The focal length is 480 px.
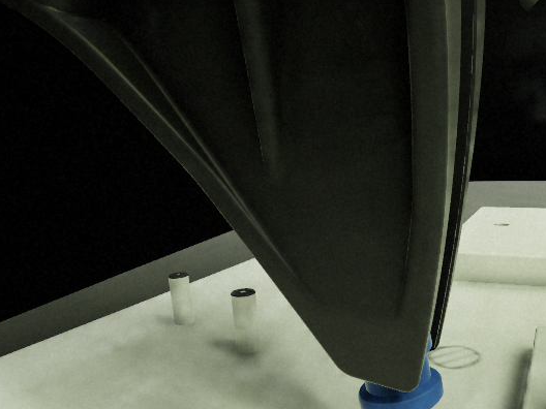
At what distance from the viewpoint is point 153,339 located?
0.519 ft

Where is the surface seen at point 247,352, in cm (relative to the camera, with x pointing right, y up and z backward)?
(-0.8, -4.6, -14.1)

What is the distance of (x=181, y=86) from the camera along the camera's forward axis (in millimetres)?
71

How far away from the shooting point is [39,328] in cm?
19.6

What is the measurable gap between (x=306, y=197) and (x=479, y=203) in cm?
48.0

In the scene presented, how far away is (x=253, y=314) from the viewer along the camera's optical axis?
0.463 ft

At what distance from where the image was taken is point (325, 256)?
0.211ft

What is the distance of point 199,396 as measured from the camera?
0.115 meters

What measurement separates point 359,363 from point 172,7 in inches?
2.38

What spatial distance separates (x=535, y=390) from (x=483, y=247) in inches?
4.73

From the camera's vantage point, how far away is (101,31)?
72mm

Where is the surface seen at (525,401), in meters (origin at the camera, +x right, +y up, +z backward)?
(0.052, -0.038, -0.081)

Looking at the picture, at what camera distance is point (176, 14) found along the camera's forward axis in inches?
2.69

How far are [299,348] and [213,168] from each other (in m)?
0.089

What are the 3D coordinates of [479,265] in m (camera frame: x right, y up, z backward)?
(0.087, -0.024, -0.187)

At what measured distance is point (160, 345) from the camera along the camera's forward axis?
0.152 m
